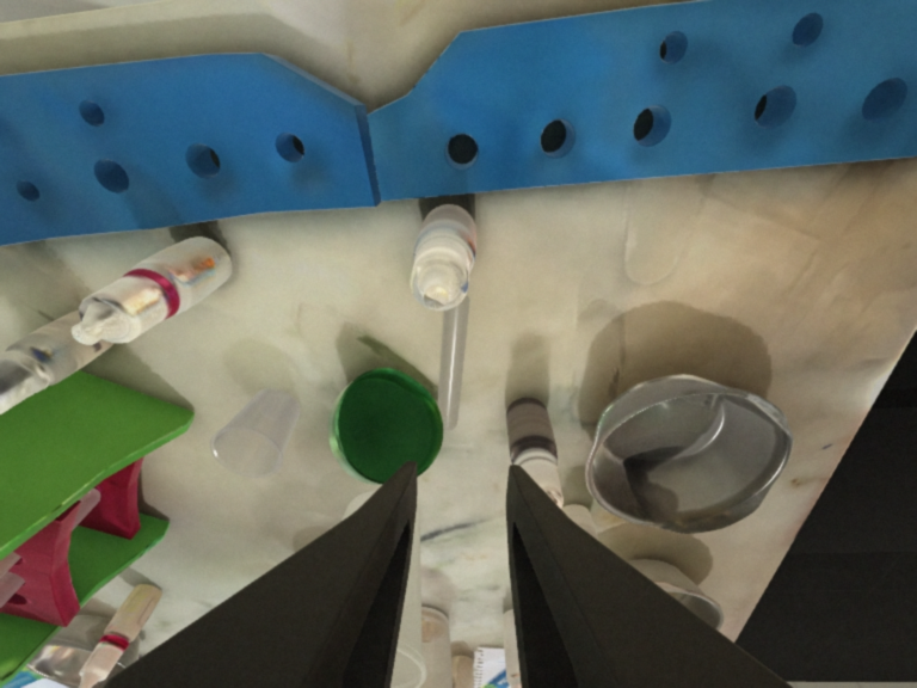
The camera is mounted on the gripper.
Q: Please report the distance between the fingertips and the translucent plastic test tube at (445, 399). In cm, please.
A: 8.5 centimetres
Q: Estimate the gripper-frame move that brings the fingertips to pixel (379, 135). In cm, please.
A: 2.9 centimetres left; 9.2 centimetres up; 5.9 centimetres forward
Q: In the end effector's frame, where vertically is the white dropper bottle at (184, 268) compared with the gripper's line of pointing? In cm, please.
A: 4.8 centimetres up
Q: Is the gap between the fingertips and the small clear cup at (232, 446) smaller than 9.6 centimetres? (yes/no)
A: No
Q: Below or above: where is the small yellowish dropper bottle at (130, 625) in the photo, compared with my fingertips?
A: Below
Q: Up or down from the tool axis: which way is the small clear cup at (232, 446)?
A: Down
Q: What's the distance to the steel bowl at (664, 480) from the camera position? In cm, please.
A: 22.4 centimetres
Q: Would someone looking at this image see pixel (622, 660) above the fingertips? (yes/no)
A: No
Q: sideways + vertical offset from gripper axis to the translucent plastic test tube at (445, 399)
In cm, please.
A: 0.9 centimetres left; 2.1 centimetres down
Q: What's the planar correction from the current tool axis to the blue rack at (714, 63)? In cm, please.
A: 7.4 centimetres right; 11.0 centimetres up
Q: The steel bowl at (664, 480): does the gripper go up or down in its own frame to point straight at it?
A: Down
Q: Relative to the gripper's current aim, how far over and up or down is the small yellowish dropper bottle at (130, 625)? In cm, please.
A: 24.6 centimetres left; 22.6 centimetres down
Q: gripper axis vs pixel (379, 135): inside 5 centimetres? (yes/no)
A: No
